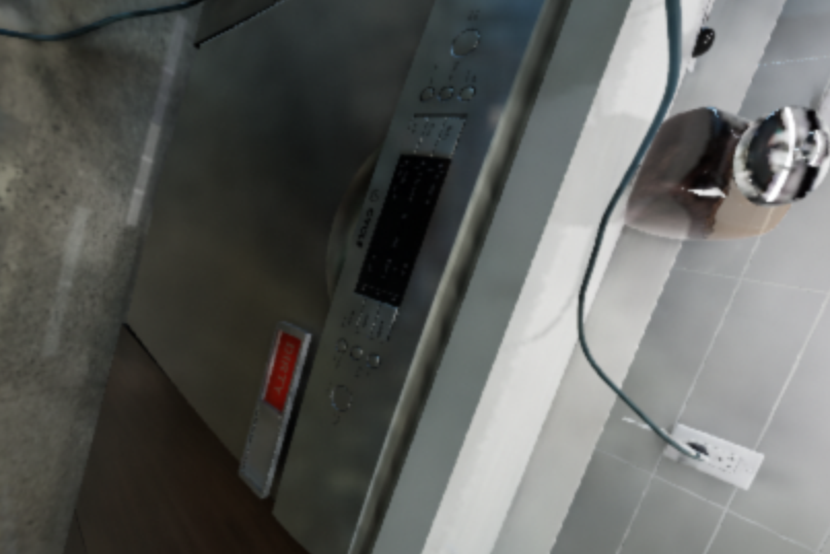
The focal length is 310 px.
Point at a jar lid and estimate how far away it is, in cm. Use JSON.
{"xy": [775, 163], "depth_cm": 41.4}
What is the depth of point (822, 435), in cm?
50.2
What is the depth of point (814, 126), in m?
0.413
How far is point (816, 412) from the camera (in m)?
0.508
